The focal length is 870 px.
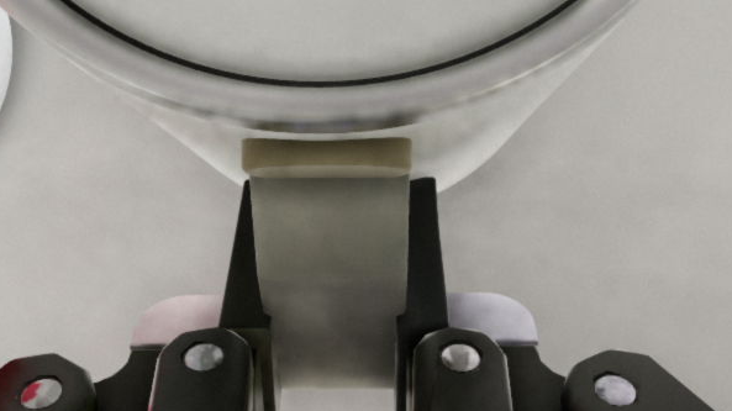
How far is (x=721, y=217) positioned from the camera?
0.193 m

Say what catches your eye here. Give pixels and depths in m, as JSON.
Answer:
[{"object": "white mug", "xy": [293, 145], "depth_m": 0.092}]

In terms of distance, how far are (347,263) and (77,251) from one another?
103 millimetres

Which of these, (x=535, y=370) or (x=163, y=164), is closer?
(x=535, y=370)

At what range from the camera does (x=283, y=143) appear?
92 mm

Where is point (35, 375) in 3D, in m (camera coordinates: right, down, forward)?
(-0.040, 0.021, 0.106)

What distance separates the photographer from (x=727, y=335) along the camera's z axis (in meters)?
0.191

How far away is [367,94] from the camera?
0.083 metres

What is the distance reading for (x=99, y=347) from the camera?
191 millimetres

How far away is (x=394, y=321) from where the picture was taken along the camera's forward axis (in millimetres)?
119

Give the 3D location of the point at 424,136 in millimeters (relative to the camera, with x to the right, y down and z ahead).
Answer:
(6, -8, 98)

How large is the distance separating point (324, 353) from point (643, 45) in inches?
4.52

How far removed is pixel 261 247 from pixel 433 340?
0.97 inches

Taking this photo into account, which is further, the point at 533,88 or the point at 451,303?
the point at 451,303

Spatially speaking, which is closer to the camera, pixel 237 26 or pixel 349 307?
pixel 237 26

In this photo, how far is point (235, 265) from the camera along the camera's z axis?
0.126 meters

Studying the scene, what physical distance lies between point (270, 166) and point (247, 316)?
3.2 cm

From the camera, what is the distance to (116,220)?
0.636ft
